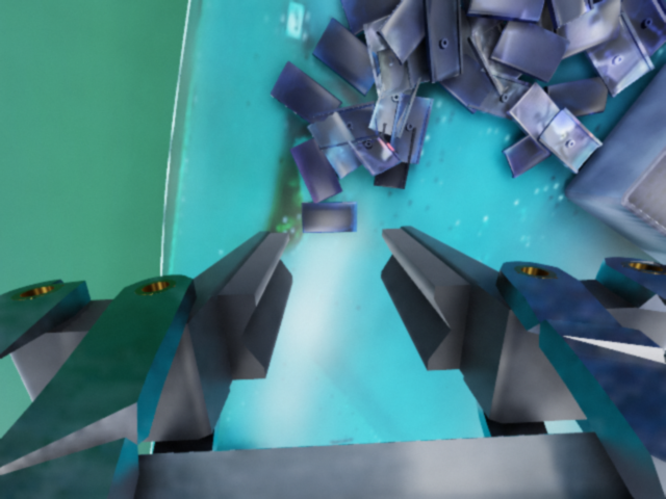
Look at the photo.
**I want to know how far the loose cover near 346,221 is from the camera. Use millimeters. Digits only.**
132

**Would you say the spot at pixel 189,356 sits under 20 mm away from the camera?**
No

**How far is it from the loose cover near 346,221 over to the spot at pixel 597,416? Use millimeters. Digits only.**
114

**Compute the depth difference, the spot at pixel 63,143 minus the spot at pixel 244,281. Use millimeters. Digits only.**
60

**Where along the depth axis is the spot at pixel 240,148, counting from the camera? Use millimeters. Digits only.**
123

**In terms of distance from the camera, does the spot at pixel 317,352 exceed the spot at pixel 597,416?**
Yes

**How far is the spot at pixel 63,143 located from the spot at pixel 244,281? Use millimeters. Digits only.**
131

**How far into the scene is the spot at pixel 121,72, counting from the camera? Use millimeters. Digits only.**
113

